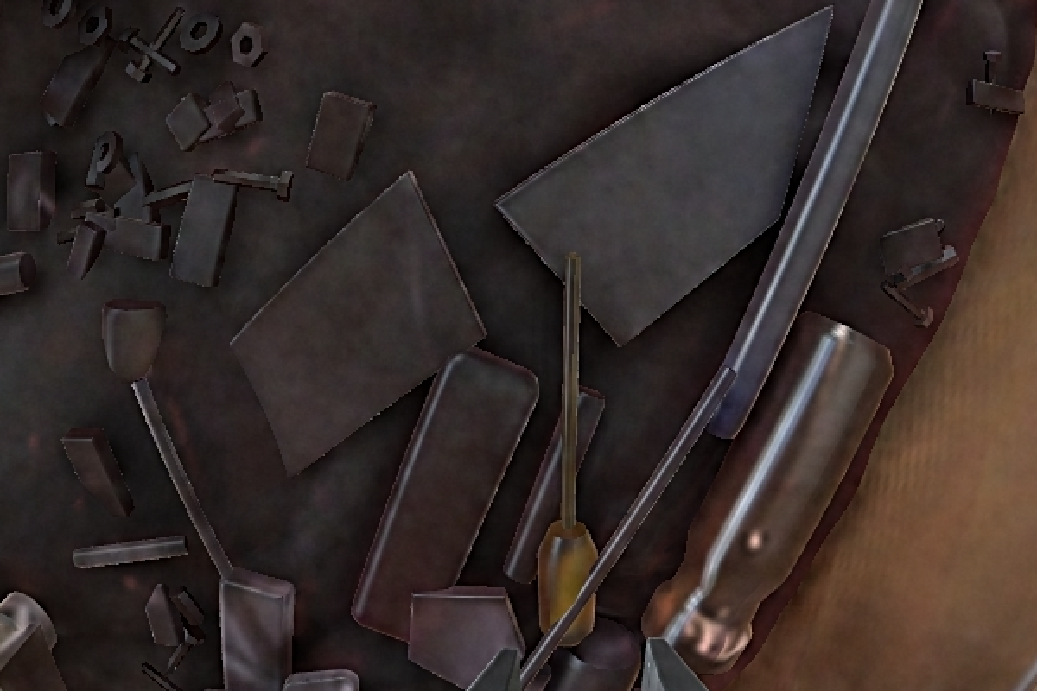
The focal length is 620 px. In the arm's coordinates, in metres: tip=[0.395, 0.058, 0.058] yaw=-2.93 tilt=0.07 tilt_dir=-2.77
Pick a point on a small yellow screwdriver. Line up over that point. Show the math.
Small yellow screwdriver: pixel (557, 555)
Where the gripper would land: (576, 604)
Gap right in the image ≈ -0.005 m
Gap up in the image ≈ 0.011 m
Image right, in the arm's axes = (cos(yaw), sin(yaw)) = (cos(-2.93), sin(-2.93)) = (-0.978, -0.210)
Image up, in the arm's axes = (-sin(yaw), cos(yaw)) = (0.210, -0.978)
Move = gap right × image right + gap up × image up = -0.005 × (-0.978, -0.210) + 0.011 × (0.210, -0.978) = (0.007, -0.010) m
Target = tip + move = (0.395, 0.058) + (0.007, -0.010) = (0.402, 0.048) m
Length of the move = √(0.007² + (-0.010)²) = 0.012 m
Lined up already (within 0.02 m)? 0.012 < 0.02, so yes
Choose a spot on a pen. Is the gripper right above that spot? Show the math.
Pen: pixel (859, 87)
Where the gripper would land: (576, 604)
Gap right in the image ≈ 0.047 m
Gap up in the image ≈ 0.104 m
Image right, in the arm's axes = (cos(yaw), sin(yaw)) = (cos(-2.93), sin(-2.93)) = (-0.978, -0.210)
Image up, in the arm's axes = (-sin(yaw), cos(yaw)) = (0.210, -0.978)
Move = gap right × image right + gap up × image up = 0.047 × (-0.978, -0.210) + 0.104 × (0.210, -0.978) = (-0.024, -0.112) m
Target = tip + move = (0.395, 0.058) + (-0.024, -0.112) = (0.371, -0.054) m
Length of the move = √((-0.024)² + (-0.112)²) = 0.115 m
Lined up (within 0.02 m)? 0.115 ≥ 0.02, so no
